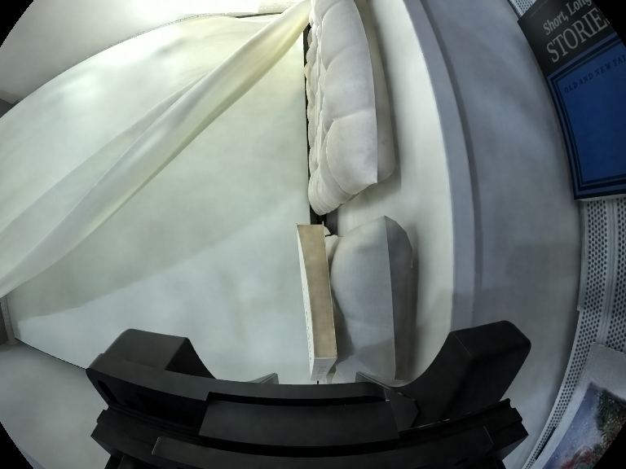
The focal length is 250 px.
[request] Give me the depth of the tufted cushion at x=339, y=146. Measure in centimetres. Roughly is fine. Don't use digits.
[reply] Twenty-two centimetres.
[request] Which one is deeper in the image, the rectangular slab at x=321, y=341 or the spot at pixel x=192, y=69?
[reply] The spot at pixel x=192, y=69.
[request] For this image, determine the depth of the spot at pixel x=337, y=32. Measure in centimetres. Roughly is fine. Don't use digits.
[reply] Twenty centimetres.
[request] Given the spot at pixel x=200, y=52 and the spot at pixel x=288, y=20, return the one closer to the camera.
[reply] The spot at pixel x=288, y=20.
[request] What's the distance from my viewpoint to the spot at pixel x=88, y=111? Measure in centimetres. Roughly is fine. Don't use digits.
[reply] Forty-four centimetres.
